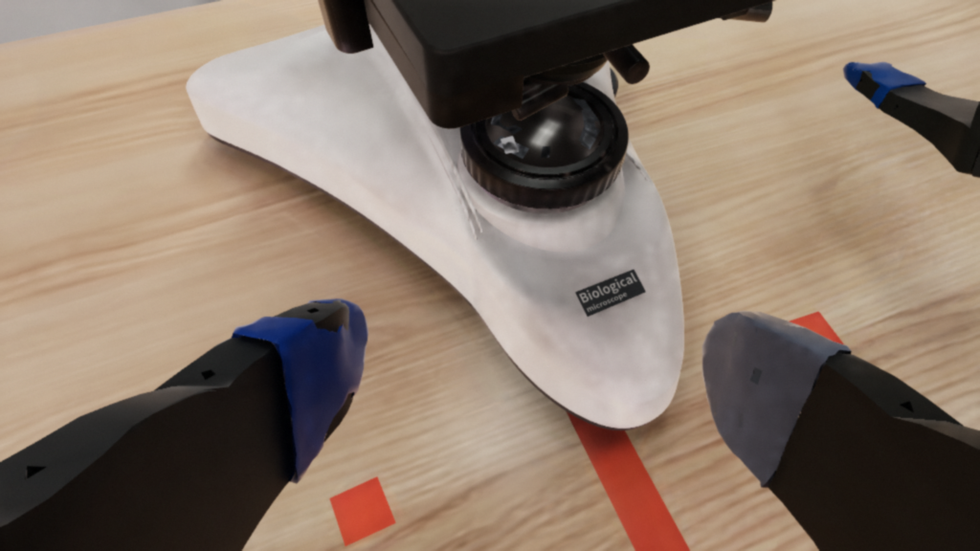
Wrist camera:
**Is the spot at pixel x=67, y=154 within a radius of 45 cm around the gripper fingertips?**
yes

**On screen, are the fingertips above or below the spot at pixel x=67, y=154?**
below

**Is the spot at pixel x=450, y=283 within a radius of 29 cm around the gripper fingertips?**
yes

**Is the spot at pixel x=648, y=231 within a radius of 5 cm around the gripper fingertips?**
no

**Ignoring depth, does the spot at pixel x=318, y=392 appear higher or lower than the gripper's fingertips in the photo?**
lower

